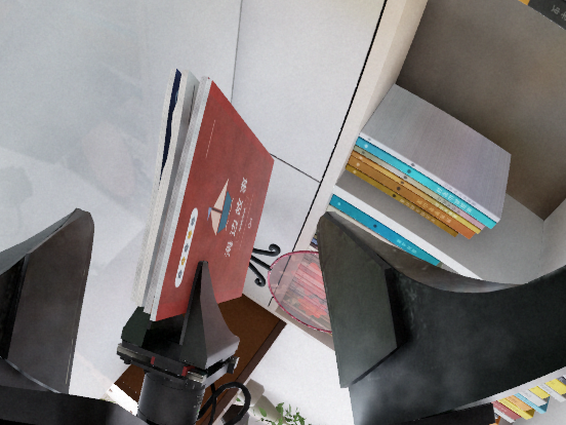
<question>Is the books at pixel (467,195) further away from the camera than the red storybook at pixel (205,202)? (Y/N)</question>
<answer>Y</answer>
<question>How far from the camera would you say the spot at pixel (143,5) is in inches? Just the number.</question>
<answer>12.4</answer>
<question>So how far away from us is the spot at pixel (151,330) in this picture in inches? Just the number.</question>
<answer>12.1</answer>
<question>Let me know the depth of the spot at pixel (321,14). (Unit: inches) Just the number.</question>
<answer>16.7</answer>
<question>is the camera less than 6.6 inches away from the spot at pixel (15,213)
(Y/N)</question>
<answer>N</answer>
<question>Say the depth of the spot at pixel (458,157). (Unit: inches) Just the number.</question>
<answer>21.8</answer>
